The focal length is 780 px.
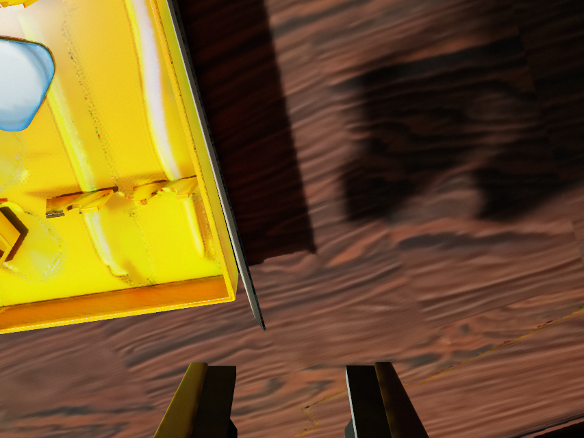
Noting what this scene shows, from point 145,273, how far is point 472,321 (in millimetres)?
126

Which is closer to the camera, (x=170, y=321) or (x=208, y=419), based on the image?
(x=208, y=419)

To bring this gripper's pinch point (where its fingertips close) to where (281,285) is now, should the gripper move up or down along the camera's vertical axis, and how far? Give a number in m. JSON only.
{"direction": "up", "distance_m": 0.024}

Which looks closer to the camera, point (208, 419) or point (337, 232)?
point (208, 419)

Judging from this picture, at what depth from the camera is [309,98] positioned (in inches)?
10.04

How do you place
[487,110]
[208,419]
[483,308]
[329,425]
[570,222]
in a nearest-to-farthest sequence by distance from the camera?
1. [208,419]
2. [487,110]
3. [570,222]
4. [483,308]
5. [329,425]

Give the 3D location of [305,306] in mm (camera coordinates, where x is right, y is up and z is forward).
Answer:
(5, -34, 299)

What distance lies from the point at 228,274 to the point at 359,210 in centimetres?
5.2

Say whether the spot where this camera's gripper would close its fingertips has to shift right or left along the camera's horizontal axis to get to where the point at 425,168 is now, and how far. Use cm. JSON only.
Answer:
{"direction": "right", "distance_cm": 4.6}

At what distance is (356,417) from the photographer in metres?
0.178

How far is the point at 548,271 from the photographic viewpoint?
0.290 metres

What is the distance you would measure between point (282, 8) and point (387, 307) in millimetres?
122

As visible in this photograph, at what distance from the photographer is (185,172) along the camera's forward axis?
0.862ft

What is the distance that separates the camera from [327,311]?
0.300 m

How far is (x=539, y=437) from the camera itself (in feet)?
1.096

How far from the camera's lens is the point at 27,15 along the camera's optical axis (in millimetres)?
235

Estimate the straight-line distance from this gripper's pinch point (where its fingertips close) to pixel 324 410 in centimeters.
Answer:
12.5

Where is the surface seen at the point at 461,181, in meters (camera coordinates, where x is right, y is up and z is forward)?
(0.059, 0.013, 0.270)

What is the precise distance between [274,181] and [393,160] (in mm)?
42

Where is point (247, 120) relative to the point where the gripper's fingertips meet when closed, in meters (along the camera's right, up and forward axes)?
(-0.015, 0.082, 0.052)

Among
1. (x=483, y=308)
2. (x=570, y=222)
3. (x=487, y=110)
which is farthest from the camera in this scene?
(x=483, y=308)

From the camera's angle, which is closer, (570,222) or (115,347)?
(570,222)

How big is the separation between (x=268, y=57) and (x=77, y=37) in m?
0.059

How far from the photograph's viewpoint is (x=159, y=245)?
0.911 ft

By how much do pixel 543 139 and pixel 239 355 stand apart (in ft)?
0.467

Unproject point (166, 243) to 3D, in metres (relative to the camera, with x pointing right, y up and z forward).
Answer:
(-0.045, -0.009, 0.277)

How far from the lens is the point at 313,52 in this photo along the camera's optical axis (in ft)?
0.811
